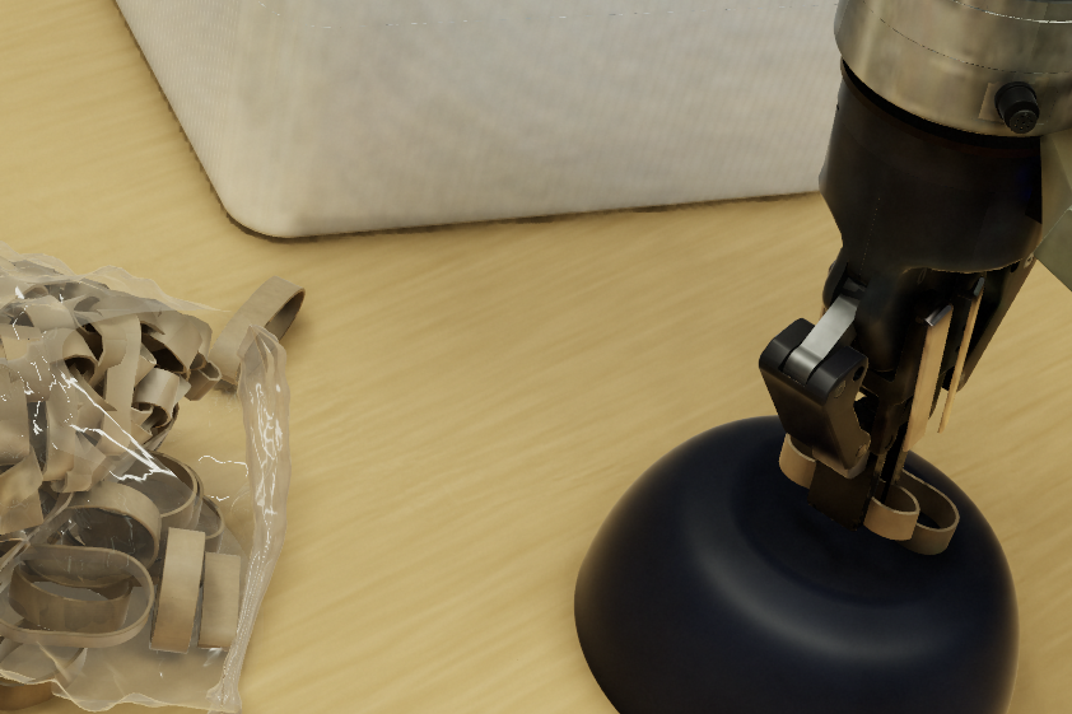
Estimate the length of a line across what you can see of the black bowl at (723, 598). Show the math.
Actual size ~ 16.3 cm
Opposite edges: (582, 561), (1017, 674)
Size in pixels = sqrt((1017 - 582)**2 + (674 - 561)**2) = 449 px
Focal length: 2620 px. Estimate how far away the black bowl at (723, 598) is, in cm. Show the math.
Depth = focal length * actual size / size in pixels = 2620 * 16.3 / 449 = 95.1 cm
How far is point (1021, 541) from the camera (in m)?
1.071
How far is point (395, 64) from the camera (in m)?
1.024
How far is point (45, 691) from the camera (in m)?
0.858
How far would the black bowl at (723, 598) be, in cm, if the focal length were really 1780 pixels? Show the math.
Depth = focal length * actual size / size in pixels = 1780 * 16.3 / 449 = 64.6 cm
